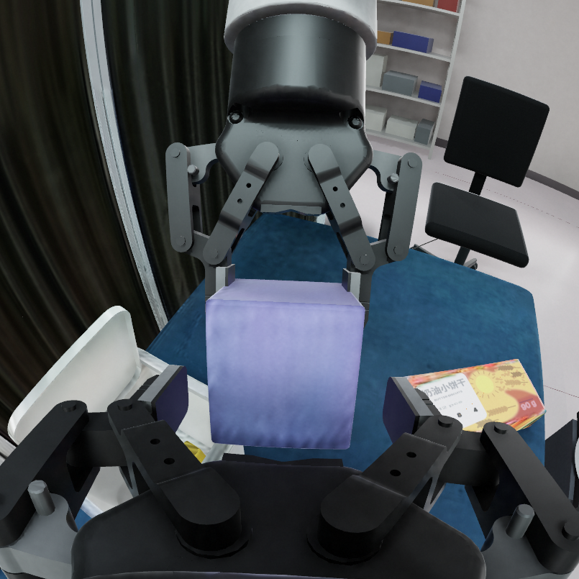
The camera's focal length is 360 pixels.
Can you tell how far pixel x=304, y=29 is from the camera, in cm? Number only.
13.8
Which is closest to the camera between the purple cube at x=268, y=347 and pixel x=282, y=453?
purple cube at x=268, y=347
Tell me the distance from the camera to pixel x=126, y=418. Report lengths in cm. Number only.
9.3
Say whether pixel x=98, y=349 is located less than 10 centimetres from the camera that shot this.
no
whats closer to the camera pixel x=432, y=452 or pixel x=303, y=149
pixel x=432, y=452
Tell me how far into the scene pixel x=434, y=236 sits, measured from the camera. Report lengths in cm. Number only.
125.1
